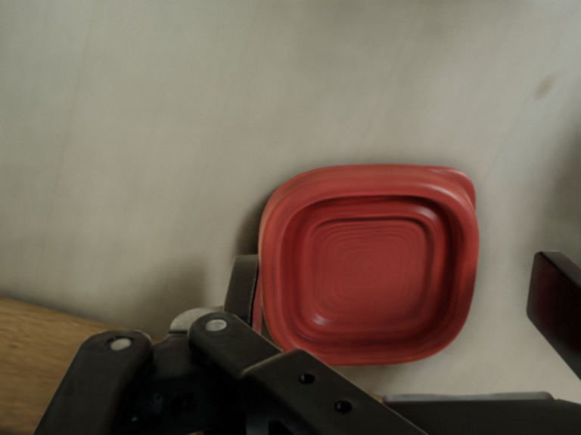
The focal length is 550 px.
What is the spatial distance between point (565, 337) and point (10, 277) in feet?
0.546

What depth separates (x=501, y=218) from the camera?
17.4cm

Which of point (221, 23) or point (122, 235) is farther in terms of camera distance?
point (122, 235)

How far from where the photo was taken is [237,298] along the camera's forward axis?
0.130 meters

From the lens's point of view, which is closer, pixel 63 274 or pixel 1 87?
pixel 1 87

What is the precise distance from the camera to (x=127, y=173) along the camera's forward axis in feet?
0.543

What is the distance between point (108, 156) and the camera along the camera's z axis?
0.536 ft

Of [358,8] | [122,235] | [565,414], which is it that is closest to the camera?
[565,414]

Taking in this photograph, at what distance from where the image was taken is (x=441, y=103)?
16.0 cm

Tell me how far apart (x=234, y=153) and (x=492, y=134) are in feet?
0.254

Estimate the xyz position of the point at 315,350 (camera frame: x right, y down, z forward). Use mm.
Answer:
(8, 44, 179)

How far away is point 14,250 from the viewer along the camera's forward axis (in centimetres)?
17.5

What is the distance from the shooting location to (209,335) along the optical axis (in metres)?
0.109

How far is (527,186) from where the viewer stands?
17.0 cm

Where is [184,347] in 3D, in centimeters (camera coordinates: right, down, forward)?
(-2.2, 2.7, 11.5)

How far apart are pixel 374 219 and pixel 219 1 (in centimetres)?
7.6

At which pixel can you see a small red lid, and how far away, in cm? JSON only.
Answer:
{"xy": [393, 256], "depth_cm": 17.2}

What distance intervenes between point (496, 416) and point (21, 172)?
14.4 centimetres
